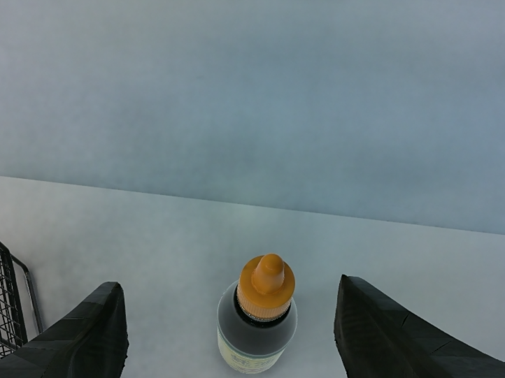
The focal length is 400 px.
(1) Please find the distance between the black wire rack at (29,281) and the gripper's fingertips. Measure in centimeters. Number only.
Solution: 31.1
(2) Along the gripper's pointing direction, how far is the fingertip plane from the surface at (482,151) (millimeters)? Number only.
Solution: 195
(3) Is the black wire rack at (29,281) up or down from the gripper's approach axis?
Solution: down
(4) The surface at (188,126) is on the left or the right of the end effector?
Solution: left
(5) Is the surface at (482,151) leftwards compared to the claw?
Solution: No.
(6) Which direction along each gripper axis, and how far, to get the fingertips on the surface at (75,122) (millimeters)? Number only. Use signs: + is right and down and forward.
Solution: [-122, -17, 244]
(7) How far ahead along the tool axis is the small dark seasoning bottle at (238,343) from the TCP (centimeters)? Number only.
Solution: 10.9
